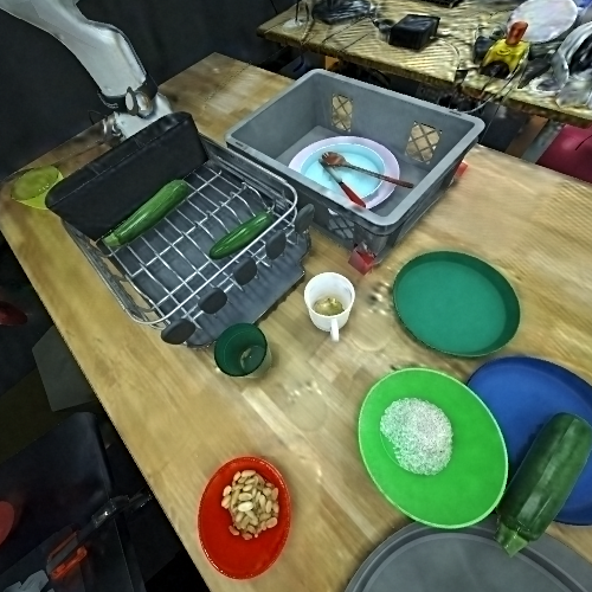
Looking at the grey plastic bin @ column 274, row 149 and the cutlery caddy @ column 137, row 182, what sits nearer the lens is the cutlery caddy.
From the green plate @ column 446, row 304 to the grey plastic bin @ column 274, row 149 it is 0.514 m.
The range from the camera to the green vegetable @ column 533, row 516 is 0.260 m.
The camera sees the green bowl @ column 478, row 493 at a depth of 0.282 m.
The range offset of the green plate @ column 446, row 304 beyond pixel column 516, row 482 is 0.139 m.
